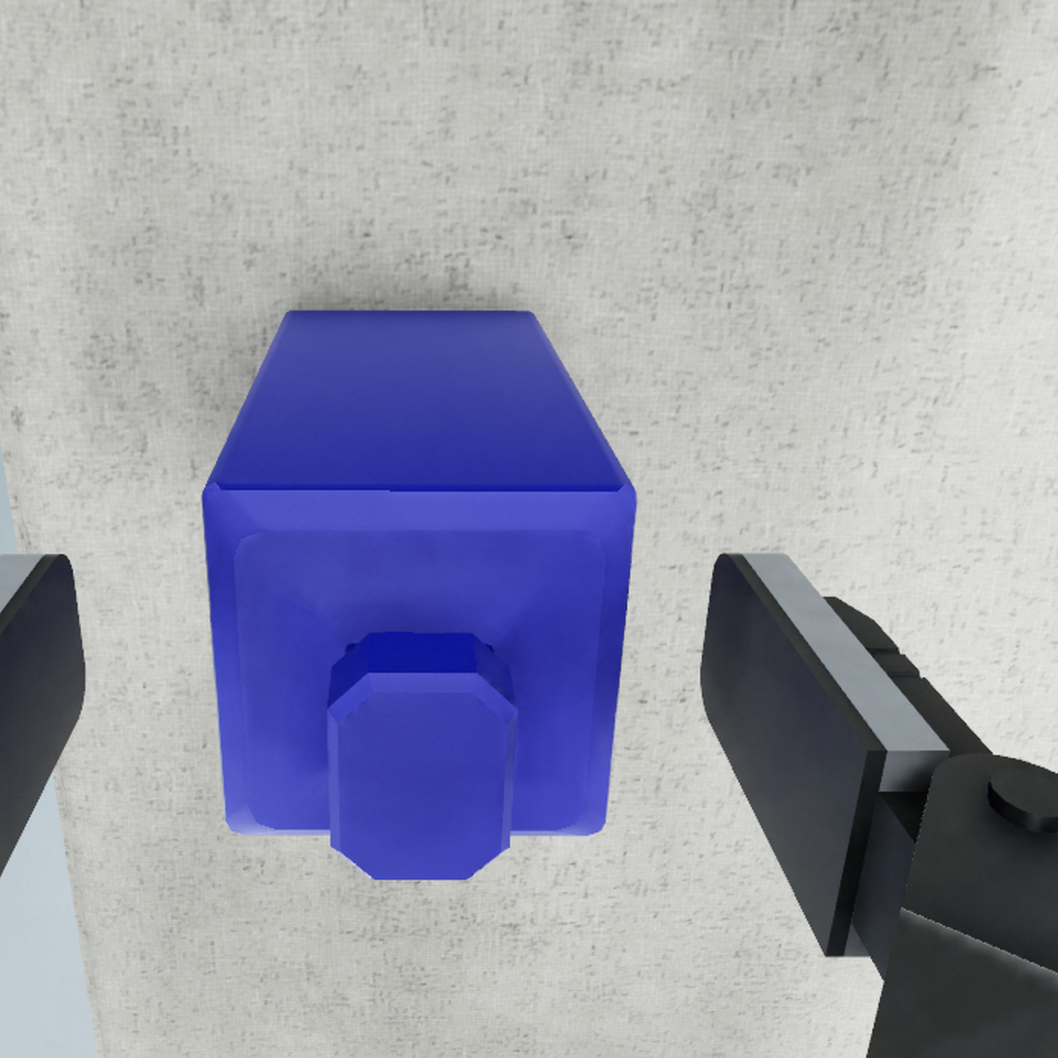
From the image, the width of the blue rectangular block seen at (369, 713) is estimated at 4.3 centimetres.
